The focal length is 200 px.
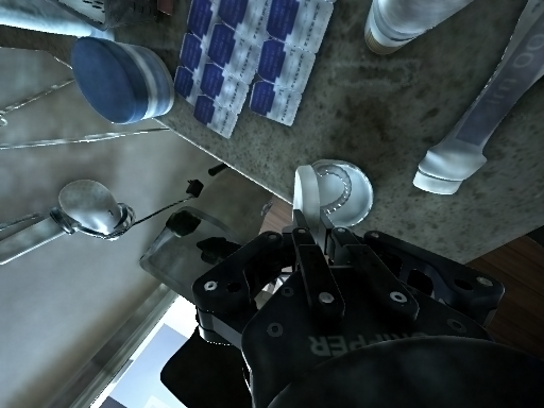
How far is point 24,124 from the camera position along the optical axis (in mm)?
274

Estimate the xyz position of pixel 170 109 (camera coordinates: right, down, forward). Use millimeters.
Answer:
(-123, -114, 237)

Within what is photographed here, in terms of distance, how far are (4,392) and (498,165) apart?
3.689ft

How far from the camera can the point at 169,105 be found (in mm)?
225

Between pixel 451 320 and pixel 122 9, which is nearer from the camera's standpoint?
pixel 451 320

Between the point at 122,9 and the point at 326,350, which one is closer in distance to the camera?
the point at 326,350

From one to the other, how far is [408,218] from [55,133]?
1.692ft

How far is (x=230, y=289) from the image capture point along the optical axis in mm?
82

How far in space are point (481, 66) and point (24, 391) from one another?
1.232 metres

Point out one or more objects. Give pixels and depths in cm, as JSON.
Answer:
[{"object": "toothpaste tube", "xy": [519, 78], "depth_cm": 12.6}, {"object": "small bottle", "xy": [386, 28], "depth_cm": 8.8}]

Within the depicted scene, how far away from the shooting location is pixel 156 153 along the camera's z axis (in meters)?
0.547

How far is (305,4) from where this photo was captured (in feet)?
0.458

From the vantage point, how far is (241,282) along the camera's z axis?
81mm

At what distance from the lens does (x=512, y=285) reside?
1110 mm

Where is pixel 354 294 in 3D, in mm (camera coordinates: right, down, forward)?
(33, 36, 79)

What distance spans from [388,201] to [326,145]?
8.8cm

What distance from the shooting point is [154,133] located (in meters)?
0.499

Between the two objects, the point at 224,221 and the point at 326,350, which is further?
the point at 224,221
